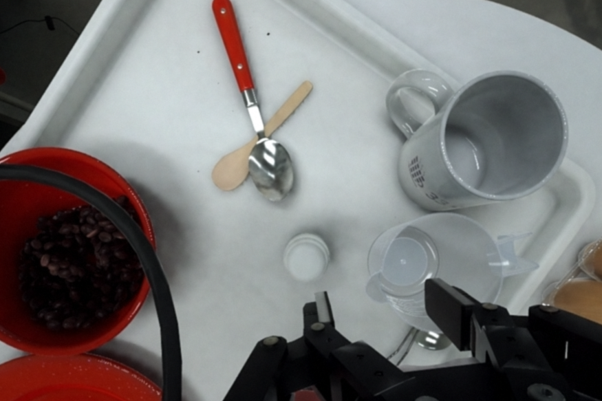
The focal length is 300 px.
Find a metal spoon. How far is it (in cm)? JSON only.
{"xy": [263, 164], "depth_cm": 28.2}
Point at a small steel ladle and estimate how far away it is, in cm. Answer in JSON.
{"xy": [422, 341], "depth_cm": 29.0}
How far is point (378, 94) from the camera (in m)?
0.281
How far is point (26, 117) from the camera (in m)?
1.005
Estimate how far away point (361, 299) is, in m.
0.290
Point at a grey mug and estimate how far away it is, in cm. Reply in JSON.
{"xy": [509, 131], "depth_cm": 23.4}
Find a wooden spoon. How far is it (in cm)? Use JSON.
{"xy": [228, 175], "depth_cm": 28.3}
